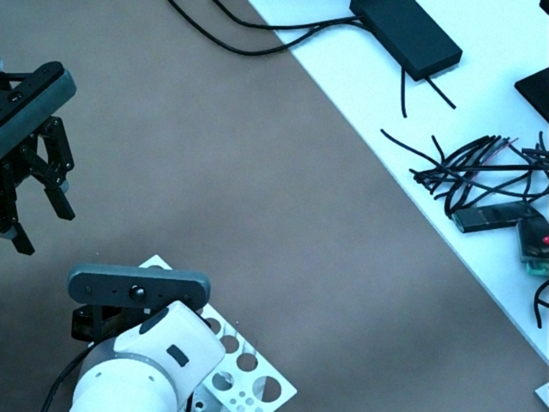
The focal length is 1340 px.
Input: What's the depth of pixel (507, 96) in this frame?
A: 1.83 m
B: 1.05 m
C: 0.60 m
Output: A
Input: What's the depth of pixel (82, 299) in this frame?
A: 1.15 m
B: 1.90 m
Output: A
Input: Say how far pixel (485, 279) is from pixel (350, 196).
A: 0.33 m
B: 0.20 m
C: 0.54 m
D: 0.89 m
Output: B
Input: At what distance from the camera does pixel (490, 369) appear?
A: 1.57 m
B: 1.05 m
Output: A
Input: the camera and pixel (350, 196) more than 0.76 m apart?
A: Yes
B: No
Output: A
Input: the camera and pixel (485, 279) less than 3 m apart?
A: Yes
B: No
Output: A
Input: i need the depth for pixel (548, 333)
A: 1.61 m
B: 13.29 m
C: 3.25 m
D: 6.57 m
Output: A
Input: From the camera, how far is pixel (136, 96)?
A: 1.76 m
B: 0.97 m
Output: A
